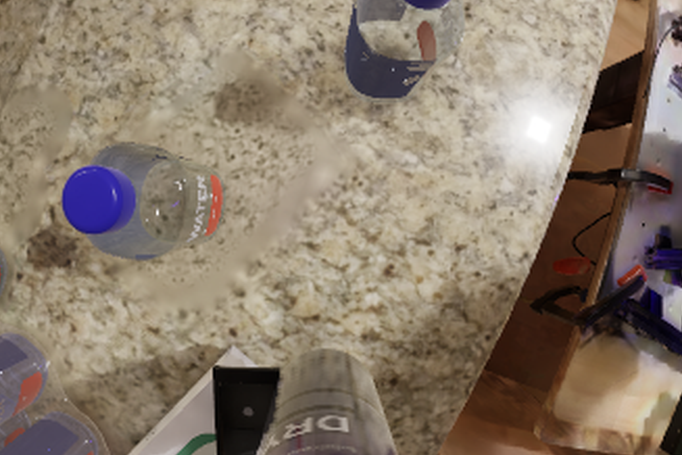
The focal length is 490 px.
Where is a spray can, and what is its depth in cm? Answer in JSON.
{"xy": [328, 418], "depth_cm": 14.7}
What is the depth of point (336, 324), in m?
0.375
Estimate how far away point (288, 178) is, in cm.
37.6
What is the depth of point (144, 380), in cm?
37.1
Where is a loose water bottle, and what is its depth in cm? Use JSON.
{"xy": [165, 218], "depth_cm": 23.6}
